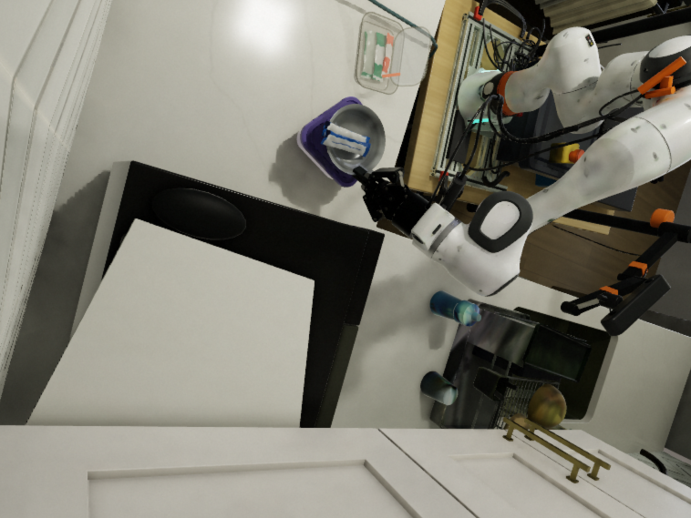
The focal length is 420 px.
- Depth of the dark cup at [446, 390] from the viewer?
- Roughly 46.0 inches from the viewpoint.
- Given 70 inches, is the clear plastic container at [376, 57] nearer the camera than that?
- Yes.
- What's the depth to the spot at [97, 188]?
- About 28.4 inches from the camera.
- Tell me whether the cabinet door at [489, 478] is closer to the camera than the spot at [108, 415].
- No.
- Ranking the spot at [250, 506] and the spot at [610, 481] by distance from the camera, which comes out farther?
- The spot at [610, 481] is further away.
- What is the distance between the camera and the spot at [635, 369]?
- 77.6 inches.
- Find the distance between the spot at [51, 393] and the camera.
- Looks like 17.2 inches.
